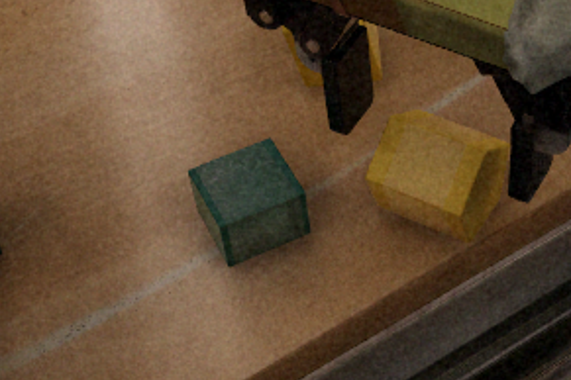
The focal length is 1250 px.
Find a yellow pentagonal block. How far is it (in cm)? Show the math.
Pixel: (426, 155)
Endpoints: (418, 222), (458, 123)
Span in the image = √((458 - 418)² + (222 - 123)²) = 107 px
Actual span ≈ 4.0 cm
Distance from the camera = focal length · actual span / span in the image = 1250 · 4.0 / 107 = 46.7 cm
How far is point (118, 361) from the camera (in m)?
0.44
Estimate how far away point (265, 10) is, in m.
0.42
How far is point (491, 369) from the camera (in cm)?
50.5
